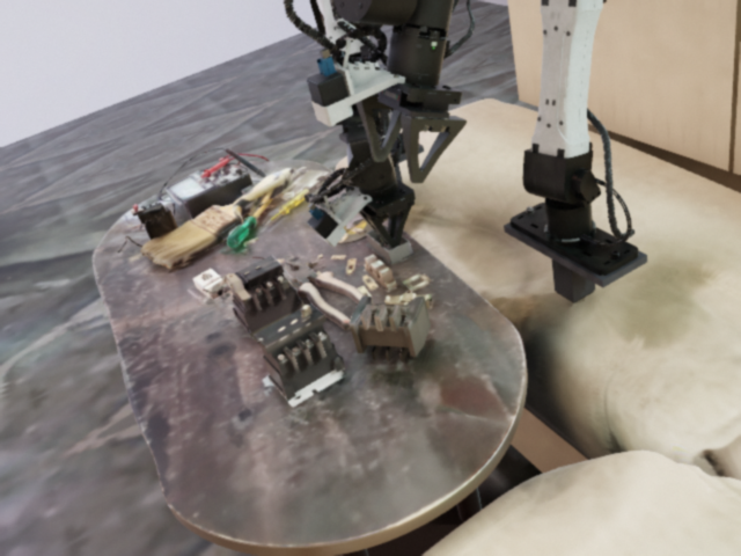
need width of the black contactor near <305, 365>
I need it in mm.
89

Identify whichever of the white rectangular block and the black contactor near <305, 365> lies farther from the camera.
white rectangular block

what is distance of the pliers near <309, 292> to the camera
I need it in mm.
1098

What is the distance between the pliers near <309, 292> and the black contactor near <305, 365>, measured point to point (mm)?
195

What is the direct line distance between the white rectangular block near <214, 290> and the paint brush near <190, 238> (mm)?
174

